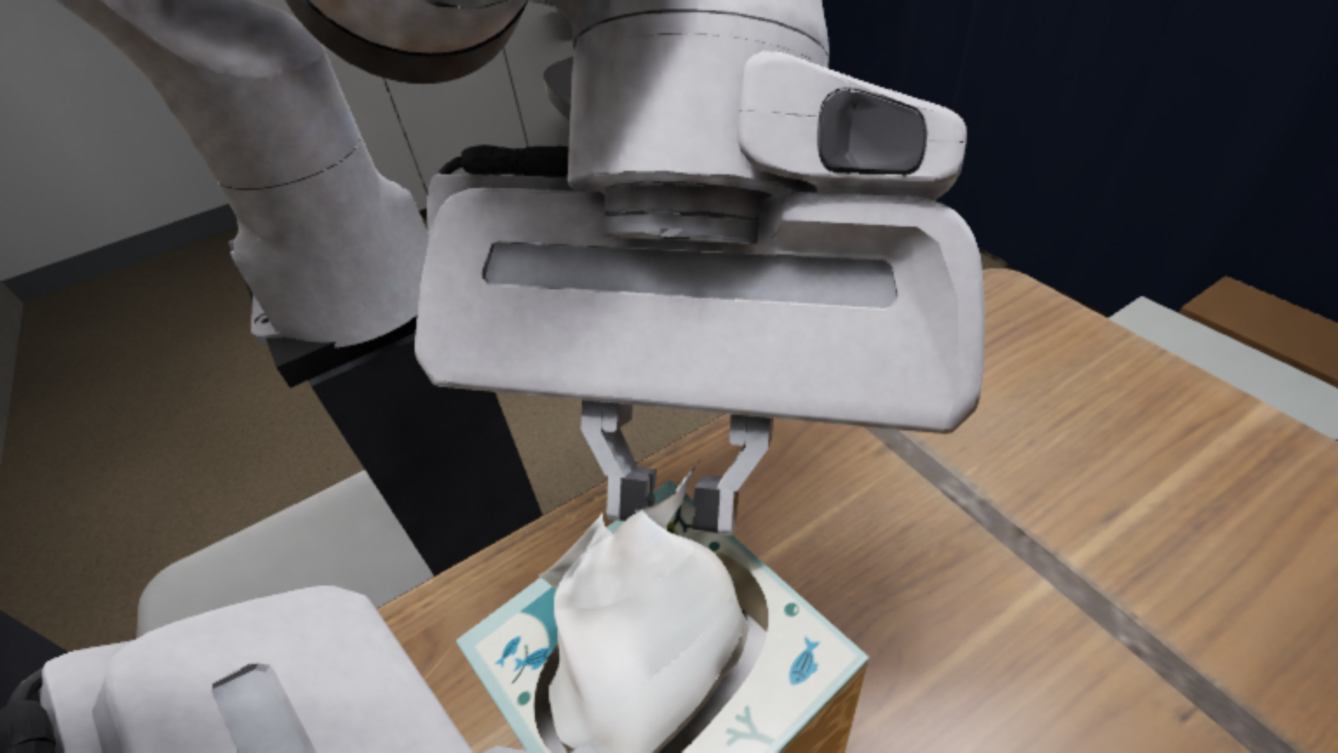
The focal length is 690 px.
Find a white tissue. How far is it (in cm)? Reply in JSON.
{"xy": [601, 610], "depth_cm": 23.0}
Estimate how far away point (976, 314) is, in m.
0.212
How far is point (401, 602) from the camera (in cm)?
42.6
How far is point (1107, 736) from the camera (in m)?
0.337
